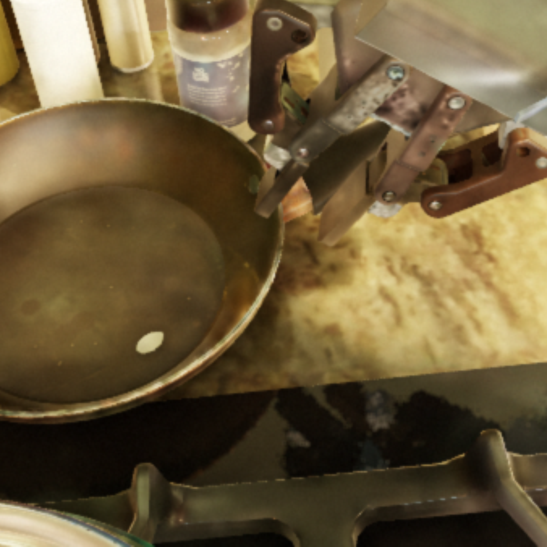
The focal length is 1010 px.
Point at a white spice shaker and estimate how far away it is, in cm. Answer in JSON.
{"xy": [72, 72], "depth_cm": 57.8}
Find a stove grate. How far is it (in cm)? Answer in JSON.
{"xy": [526, 483], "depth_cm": 38.5}
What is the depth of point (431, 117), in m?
0.37
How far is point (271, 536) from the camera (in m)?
0.41
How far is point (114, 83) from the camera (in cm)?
63.4
